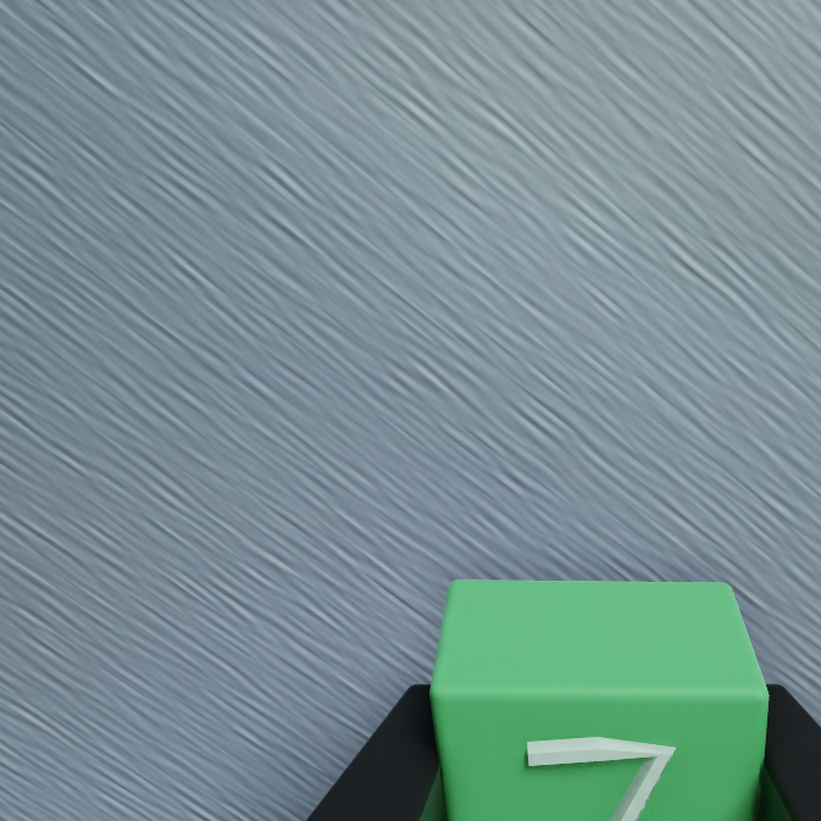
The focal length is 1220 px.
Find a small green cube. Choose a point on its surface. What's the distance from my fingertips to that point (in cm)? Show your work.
Where the fingertips would meet: at (583, 723), depth ≈ 12.6 cm
Small green cube: at (603, 705), depth ≈ 10.7 cm
Forward = object depth − fingertip depth = 10.7 − 12.6 = -1.9 cm
Right of the fingertips ≈ 0.1 cm
Down from the fingertips ≈ -0.5 cm
Total distance = √(forward² + right² + down²) = √((-1.9)² + 0.1² + (-0.5)²) = 2.0 cm
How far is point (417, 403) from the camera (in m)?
0.150
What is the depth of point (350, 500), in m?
0.154
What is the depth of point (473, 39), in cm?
13.6
